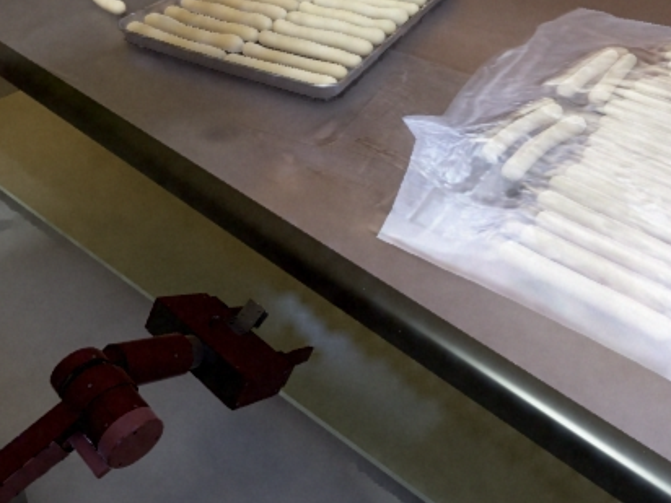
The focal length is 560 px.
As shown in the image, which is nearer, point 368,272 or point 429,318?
point 429,318

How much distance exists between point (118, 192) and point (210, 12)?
2.723 feet

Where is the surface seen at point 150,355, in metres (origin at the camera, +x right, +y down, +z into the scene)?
(-0.184, 0.104, 0.559)

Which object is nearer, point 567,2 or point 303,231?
point 303,231

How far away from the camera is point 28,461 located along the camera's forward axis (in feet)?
1.493

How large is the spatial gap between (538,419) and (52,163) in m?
1.797

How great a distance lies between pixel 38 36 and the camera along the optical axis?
1.063 meters

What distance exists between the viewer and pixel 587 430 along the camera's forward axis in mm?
522

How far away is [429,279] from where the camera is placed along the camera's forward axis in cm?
64.7

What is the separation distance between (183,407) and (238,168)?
899mm

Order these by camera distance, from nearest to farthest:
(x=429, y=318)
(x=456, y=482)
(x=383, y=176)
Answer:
1. (x=429, y=318)
2. (x=383, y=176)
3. (x=456, y=482)

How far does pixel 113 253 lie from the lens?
5.167 ft

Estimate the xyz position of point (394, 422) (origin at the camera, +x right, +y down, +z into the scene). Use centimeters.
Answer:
(13.0, 37.3, 123.5)

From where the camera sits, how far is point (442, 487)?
1137 millimetres

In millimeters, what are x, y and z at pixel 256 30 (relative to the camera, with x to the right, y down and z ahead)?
(-148, -415, 1054)

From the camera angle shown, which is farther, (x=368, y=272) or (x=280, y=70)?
(x=280, y=70)

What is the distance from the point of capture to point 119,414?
0.467 m

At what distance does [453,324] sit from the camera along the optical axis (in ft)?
1.972

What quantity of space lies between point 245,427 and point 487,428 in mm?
600

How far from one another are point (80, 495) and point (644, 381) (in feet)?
4.070

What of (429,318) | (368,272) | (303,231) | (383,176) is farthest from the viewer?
(383,176)

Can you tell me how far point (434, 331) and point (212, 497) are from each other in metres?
0.946

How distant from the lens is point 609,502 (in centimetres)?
112.8
